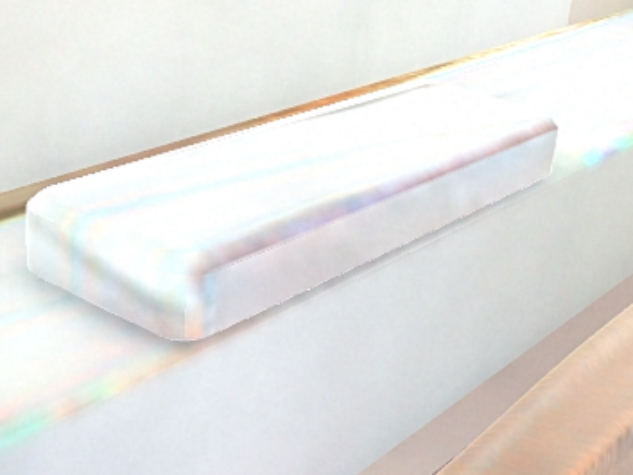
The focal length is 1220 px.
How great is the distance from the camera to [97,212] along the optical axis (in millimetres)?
270

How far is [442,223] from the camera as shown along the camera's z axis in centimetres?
32.7

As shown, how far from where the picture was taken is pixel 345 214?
0.946ft

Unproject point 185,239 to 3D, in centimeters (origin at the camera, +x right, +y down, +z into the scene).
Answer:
(-2.8, 0.0, 26.1)

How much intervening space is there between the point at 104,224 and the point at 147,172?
34 mm

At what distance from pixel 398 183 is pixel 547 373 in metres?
0.099

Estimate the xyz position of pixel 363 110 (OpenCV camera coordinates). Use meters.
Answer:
(0.014, -0.037, 0.358)

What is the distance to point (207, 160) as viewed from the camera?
307 mm

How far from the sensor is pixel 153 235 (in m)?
0.261

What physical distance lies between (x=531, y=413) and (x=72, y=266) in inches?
5.79

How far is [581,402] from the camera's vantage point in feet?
1.192

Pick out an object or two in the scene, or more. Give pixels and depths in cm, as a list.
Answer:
- white box [312, 223]: 28.0 cm

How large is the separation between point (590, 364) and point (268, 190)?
0.471 feet

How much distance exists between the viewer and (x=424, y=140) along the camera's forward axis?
33.7cm

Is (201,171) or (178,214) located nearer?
(178,214)

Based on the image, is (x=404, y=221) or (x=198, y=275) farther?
(x=404, y=221)

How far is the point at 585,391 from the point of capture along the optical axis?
36.9cm
